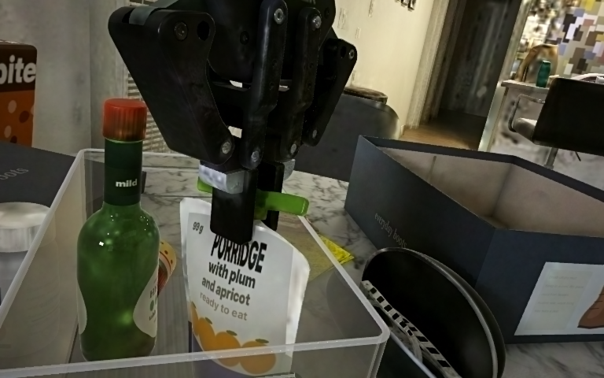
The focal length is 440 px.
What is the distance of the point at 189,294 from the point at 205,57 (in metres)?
0.147

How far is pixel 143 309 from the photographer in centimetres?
28.9

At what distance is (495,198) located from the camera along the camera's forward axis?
71.9 cm

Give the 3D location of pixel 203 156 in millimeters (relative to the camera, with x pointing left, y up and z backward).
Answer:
(38, 12, -167)

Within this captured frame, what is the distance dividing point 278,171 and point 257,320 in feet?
0.237

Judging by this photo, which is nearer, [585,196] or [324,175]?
[585,196]

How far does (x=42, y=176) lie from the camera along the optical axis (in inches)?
20.47

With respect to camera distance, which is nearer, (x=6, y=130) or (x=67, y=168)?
(x=67, y=168)

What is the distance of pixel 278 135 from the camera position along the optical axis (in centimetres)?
21.0

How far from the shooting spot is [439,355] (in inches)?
12.78

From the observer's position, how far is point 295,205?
0.650 ft

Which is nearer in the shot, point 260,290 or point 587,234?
point 260,290

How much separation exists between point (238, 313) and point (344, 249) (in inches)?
13.22

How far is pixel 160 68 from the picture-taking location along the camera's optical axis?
14.2 centimetres

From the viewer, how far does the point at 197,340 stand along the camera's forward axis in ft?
0.783

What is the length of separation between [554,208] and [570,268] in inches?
10.76

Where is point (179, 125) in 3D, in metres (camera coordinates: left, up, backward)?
(0.045, 0.023, -0.160)
